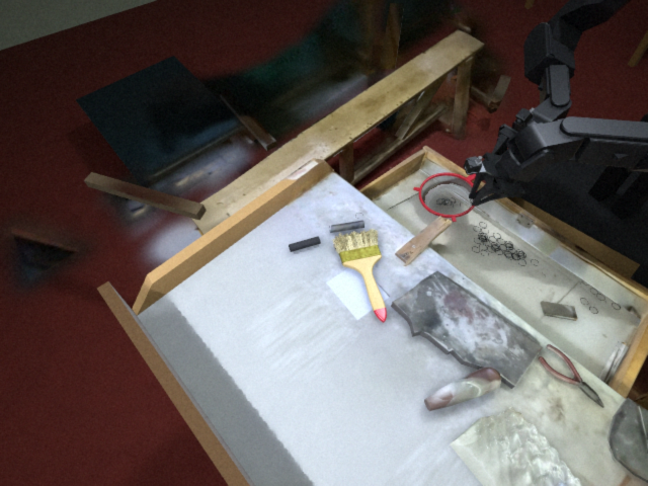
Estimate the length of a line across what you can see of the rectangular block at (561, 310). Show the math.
Actual span ≈ 7.5 cm
Endpoints: (541, 308), (576, 313)
Apparent span = √((576 - 541)² + (313 - 308)²) = 35 px
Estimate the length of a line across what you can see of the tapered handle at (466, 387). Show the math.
Actual span ≈ 12.6 cm
Endpoints: (426, 406), (499, 373)
Apparent span = √((499 - 426)² + (406 - 373)²) = 80 px
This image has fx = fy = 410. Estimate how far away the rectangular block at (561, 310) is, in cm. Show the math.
Depth = focal length × actual span / apparent span = 410 × 7.5 / 35 = 87.9 cm
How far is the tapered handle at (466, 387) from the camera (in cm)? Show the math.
Depth = focal length × actual span / apparent span = 410 × 12.6 / 80 = 64.6 cm
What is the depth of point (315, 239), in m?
0.787
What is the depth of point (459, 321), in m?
0.692
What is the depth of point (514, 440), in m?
0.589
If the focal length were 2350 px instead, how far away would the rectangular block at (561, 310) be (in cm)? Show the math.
Depth = focal length × actual span / apparent span = 2350 × 7.5 / 35 = 503.6 cm
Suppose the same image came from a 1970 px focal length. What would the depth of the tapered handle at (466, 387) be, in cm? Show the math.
Depth = focal length × actual span / apparent span = 1970 × 12.6 / 80 = 310.3 cm
